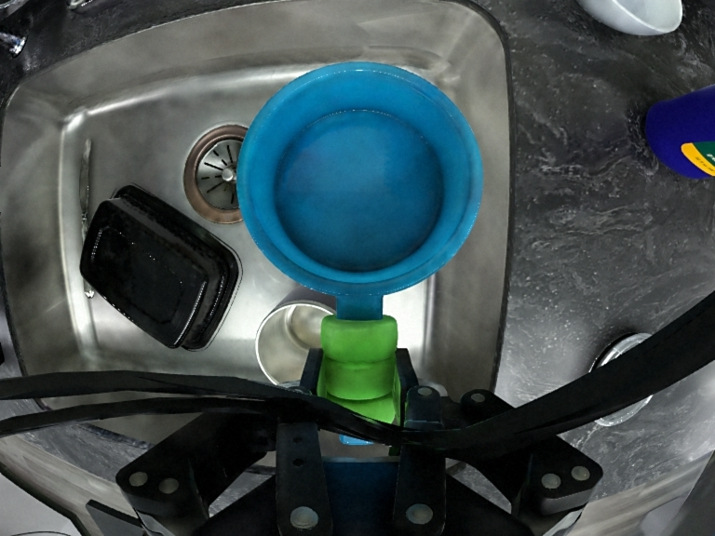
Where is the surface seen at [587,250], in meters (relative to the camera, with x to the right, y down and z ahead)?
(0.173, -0.013, 0.215)

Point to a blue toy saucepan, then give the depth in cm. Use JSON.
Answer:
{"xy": [318, 188], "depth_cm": 18.9}

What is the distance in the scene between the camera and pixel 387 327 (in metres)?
0.147

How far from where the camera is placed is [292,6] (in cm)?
21.1

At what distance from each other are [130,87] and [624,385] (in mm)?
487

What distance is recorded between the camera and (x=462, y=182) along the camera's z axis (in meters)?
0.161

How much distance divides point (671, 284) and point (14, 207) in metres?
0.718

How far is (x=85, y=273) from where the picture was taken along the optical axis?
32.7 centimetres

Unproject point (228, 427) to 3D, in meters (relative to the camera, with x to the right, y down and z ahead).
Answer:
(-0.042, 0.052, 0.097)

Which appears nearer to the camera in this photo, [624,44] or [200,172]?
[624,44]

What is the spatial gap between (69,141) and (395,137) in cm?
46.9

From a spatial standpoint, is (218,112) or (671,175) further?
(218,112)

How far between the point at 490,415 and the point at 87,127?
548 mm

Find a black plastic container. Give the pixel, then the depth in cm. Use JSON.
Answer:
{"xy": [135, 239], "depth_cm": 31.9}

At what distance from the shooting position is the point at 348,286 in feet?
0.496

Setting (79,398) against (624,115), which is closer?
(624,115)

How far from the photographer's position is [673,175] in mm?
198

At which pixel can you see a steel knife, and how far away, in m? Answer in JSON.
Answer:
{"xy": [84, 196], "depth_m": 0.357}

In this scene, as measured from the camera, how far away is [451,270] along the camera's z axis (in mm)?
331

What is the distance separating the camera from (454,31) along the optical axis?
0.233 m
